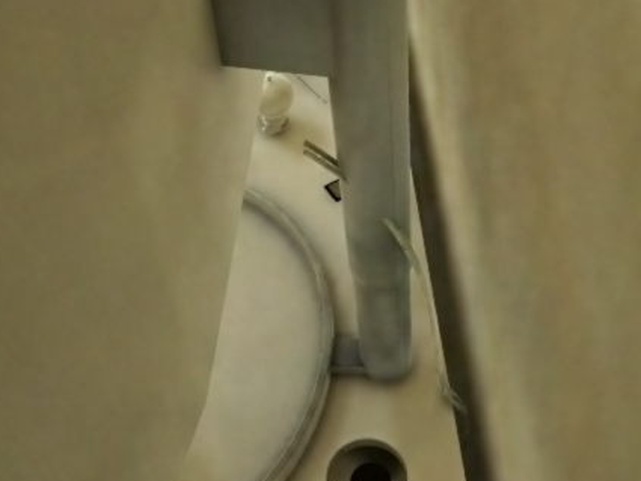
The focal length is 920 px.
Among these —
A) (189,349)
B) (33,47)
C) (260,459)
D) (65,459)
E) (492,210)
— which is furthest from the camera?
(260,459)

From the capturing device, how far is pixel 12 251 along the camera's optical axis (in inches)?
11.96

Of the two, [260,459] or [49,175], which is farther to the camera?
[260,459]

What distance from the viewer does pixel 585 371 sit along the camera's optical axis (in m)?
0.428

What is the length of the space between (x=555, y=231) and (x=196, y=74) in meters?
0.199

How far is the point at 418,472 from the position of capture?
742mm

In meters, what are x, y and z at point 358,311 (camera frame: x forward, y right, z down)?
(0.724, 0.030, 0.056)

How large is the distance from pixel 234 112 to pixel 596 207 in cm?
26.9

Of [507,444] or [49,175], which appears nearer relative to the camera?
[49,175]

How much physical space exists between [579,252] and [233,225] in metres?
0.249

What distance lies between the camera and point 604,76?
355mm

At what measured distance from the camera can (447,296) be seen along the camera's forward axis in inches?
37.54

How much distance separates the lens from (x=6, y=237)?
0.299 m

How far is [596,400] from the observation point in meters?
0.415

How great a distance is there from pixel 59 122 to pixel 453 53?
0.479m

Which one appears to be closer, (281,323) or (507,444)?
(507,444)

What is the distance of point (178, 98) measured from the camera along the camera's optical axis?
43.7cm

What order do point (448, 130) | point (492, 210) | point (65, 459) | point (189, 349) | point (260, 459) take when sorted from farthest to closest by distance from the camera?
point (448, 130)
point (260, 459)
point (492, 210)
point (189, 349)
point (65, 459)

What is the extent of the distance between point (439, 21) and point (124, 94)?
1.621ft

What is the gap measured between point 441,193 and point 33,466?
0.621m

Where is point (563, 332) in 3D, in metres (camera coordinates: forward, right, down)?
(0.465, 0.124, 0.047)

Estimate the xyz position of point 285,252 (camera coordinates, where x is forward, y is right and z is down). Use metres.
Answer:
(0.884, -0.033, 0.011)

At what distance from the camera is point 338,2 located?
475 millimetres
